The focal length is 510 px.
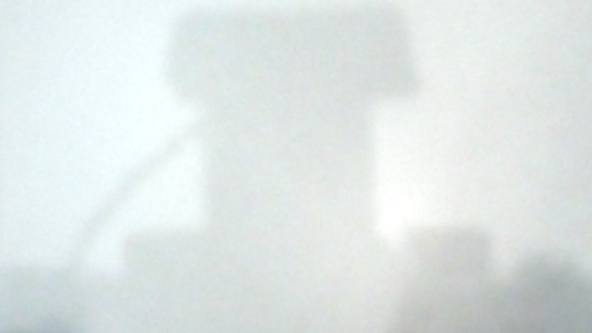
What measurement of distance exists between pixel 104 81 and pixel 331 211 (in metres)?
0.088

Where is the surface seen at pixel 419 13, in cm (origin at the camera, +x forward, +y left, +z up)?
(16.5, -4.0, 4.9)

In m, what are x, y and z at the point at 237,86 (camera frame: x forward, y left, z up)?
(0.173, 0.019, 0.026)

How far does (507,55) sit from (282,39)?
0.238 feet

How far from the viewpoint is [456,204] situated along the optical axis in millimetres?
164

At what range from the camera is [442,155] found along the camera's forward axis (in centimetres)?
16.5

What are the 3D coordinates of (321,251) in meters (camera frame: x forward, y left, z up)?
(0.170, -0.009, -0.029)

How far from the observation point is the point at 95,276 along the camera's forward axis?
18.1cm

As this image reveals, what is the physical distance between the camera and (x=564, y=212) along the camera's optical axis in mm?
160

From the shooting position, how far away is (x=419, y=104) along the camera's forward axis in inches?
6.52

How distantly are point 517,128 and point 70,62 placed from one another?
150mm

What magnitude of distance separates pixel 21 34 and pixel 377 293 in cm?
14.8

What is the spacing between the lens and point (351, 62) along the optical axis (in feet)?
0.553

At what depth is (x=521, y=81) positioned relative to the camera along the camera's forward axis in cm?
16.1

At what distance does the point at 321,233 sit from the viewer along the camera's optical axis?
0.170m

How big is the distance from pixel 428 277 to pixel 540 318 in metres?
0.040

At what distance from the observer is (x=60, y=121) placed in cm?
18.1

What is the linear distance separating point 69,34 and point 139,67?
2.6 centimetres
